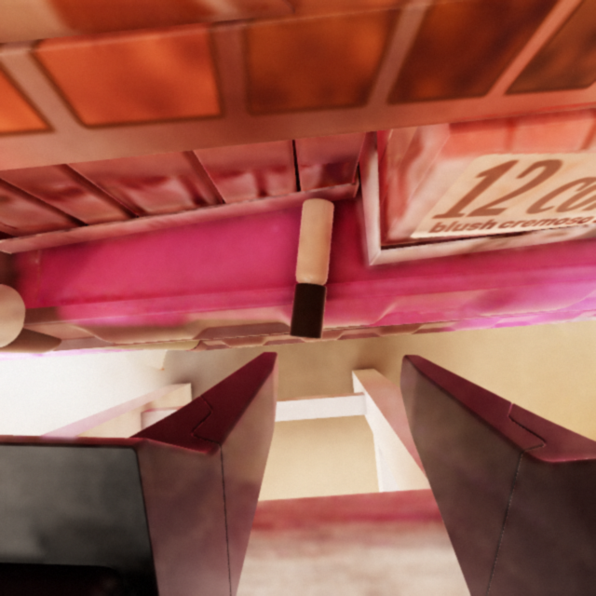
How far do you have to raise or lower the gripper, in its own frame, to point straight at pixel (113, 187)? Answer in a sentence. The gripper's vertical error to pixel (113, 187), expressed in its own frame, is 4.9 cm up.
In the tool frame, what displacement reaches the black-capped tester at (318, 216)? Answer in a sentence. The hand-frame displacement from the fingertips to the black-capped tester at (318, 216) is 0.4 cm left, 3.6 cm up and 7.5 cm forward.
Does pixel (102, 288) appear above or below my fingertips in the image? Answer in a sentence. In the image, pixel (102, 288) is above the fingertips.
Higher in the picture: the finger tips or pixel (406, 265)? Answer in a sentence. In the picture, pixel (406, 265) appears higher than the finger tips.
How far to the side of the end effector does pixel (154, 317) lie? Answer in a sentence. The off-center distance of pixel (154, 317) from the gripper centerline is 8.3 cm left.
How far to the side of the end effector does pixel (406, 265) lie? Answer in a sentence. The off-center distance of pixel (406, 265) from the gripper centerline is 3.8 cm right.
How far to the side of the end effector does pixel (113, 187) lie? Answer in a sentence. The off-center distance of pixel (113, 187) from the gripper centerline is 8.5 cm left.
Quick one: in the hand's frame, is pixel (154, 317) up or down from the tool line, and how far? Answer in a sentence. The up/down move of the end effector in its own frame that lines it up with pixel (154, 317) is 1.2 cm down.
